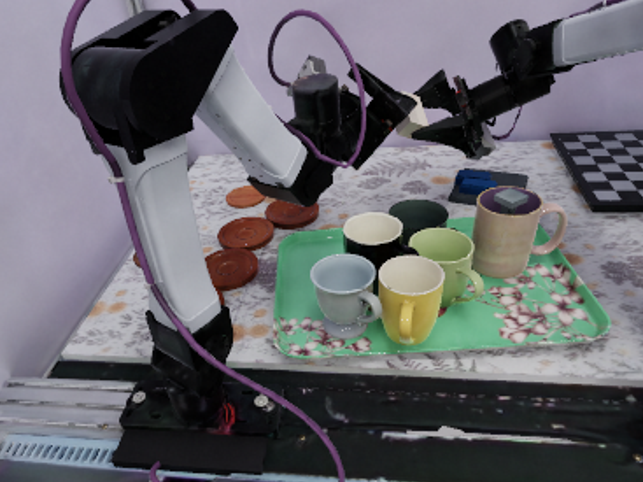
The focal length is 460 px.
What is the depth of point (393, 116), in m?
0.648
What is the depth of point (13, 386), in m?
0.675
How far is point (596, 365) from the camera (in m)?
0.579
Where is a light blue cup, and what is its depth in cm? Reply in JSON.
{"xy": [353, 295], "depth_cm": 59.3}
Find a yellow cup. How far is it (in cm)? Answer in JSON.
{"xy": [409, 286], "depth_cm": 64.8}
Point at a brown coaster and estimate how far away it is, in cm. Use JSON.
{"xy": [221, 272], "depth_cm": 81.2}
